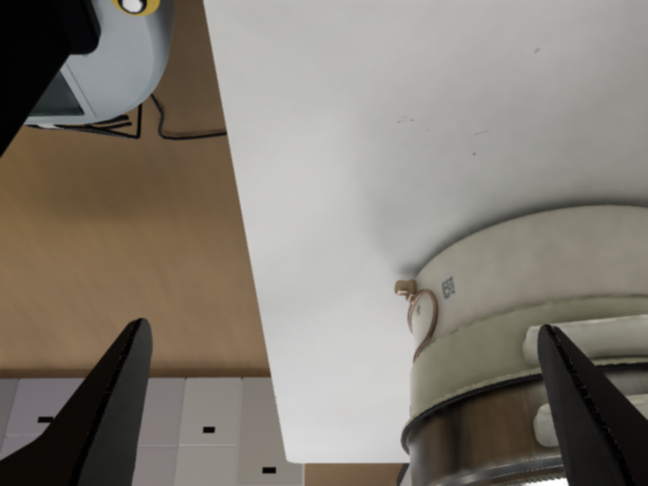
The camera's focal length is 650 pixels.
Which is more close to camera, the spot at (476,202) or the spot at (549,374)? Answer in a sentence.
Between the spot at (549,374) and the spot at (476,202), the nearer to the camera turns out to be the spot at (549,374).
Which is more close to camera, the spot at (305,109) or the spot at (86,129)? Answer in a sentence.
Between the spot at (86,129) and the spot at (305,109), the nearer to the camera turns out to be the spot at (305,109).
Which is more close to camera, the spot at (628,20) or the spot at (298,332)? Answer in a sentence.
Between the spot at (298,332) and the spot at (628,20), the nearer to the camera turns out to be the spot at (628,20).
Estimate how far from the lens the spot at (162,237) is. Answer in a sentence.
The image puts the spot at (162,237) at a depth of 1.905m.
